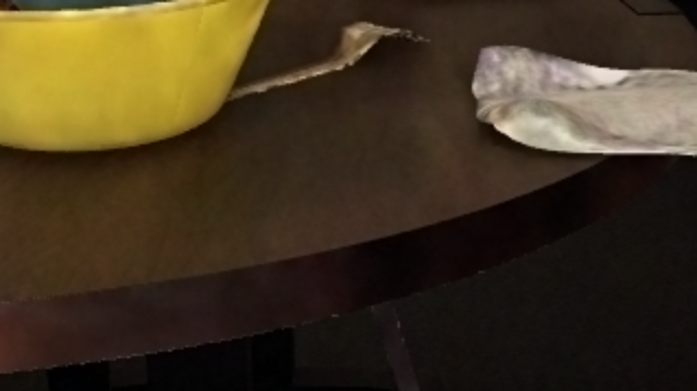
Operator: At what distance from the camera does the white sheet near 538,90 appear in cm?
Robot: 64.7 cm
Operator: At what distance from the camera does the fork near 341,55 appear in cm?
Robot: 71.5 cm
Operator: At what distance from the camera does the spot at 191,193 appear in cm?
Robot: 53.8 cm
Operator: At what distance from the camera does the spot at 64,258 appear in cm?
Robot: 47.7 cm
